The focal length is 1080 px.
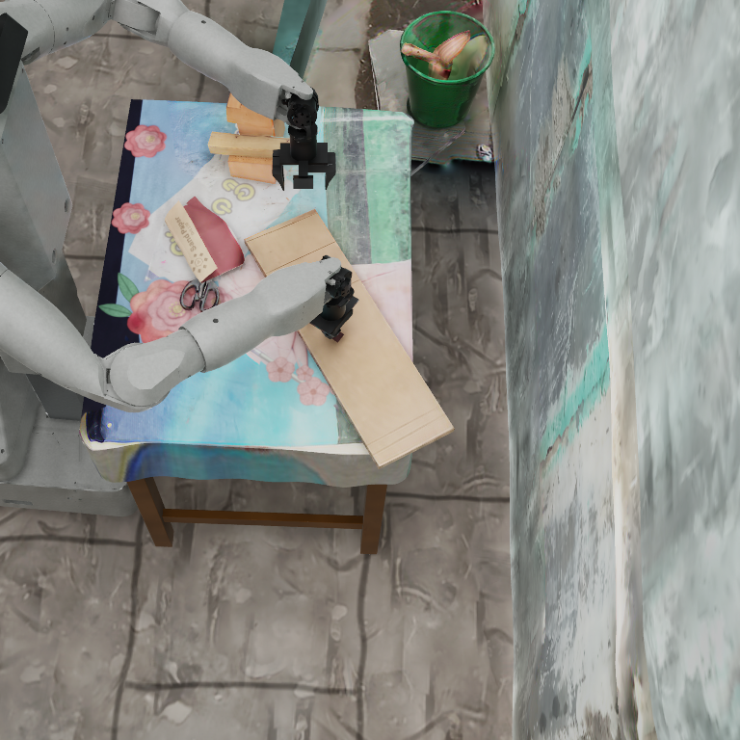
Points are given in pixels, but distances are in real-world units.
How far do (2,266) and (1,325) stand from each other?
0.104 metres

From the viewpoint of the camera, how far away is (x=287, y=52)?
342.4cm

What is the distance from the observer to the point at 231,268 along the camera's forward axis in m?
2.381

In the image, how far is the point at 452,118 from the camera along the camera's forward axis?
11.597 feet

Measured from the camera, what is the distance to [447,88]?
3.350 meters

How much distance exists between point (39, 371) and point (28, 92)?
48.4cm

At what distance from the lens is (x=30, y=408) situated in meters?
2.762

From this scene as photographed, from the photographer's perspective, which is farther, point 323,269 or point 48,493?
point 48,493

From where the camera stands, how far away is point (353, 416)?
2229 mm

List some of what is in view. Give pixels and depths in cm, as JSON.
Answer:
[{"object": "yellow wooden batten", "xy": [219, 144], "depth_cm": 245.3}, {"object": "maroon sandpaper sheet", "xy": [210, 261], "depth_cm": 236.3}, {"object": "black handled scissors", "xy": [206, 289], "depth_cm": 235.8}, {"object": "small orange wooden block", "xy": [256, 163], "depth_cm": 245.9}]

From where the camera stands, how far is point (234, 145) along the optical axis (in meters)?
2.450

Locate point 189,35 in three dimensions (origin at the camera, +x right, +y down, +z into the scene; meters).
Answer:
(-0.370, -0.687, 2.215)

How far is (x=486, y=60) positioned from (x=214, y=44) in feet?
4.758

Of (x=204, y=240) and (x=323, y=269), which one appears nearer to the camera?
(x=323, y=269)

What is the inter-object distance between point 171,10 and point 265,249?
21.06 inches

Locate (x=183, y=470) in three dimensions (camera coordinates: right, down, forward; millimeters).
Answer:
(-401, 217, 2323)

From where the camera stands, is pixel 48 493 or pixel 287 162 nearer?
pixel 287 162

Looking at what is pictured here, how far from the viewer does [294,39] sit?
11.321 feet
